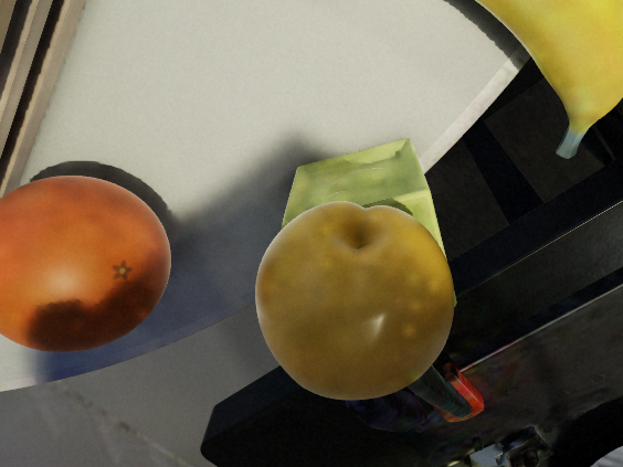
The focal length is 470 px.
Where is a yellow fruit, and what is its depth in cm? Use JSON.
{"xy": [355, 267], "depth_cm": 12.5}
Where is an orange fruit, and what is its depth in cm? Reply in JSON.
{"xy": [96, 253], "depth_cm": 16.8}
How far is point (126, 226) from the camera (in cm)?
17.9
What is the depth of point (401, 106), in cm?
20.1
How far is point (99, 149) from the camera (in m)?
0.211
